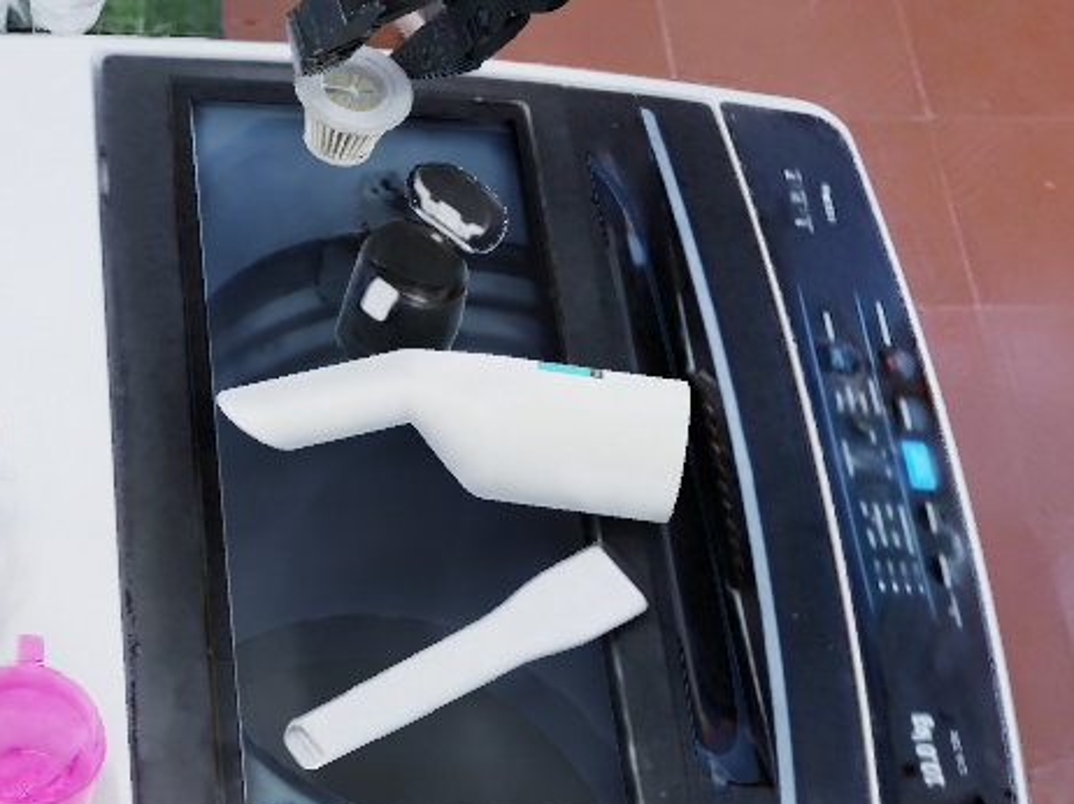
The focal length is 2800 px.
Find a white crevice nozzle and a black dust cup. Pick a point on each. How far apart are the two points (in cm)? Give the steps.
White crevice nozzle: pixel (480, 654), depth ≈ 144.8 cm
Black dust cup: pixel (389, 277), depth ≈ 156.3 cm
Offset across the image ≈ 21.6 cm
Depth offset = 156.3 − 144.8 = 11.5 cm
Straight-line distance = √(offset across the image² + depth offset²) = √(21.6² + 11.5²) = 24.5 cm
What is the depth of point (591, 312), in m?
1.61
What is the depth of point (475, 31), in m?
1.45
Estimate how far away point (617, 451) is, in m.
1.47
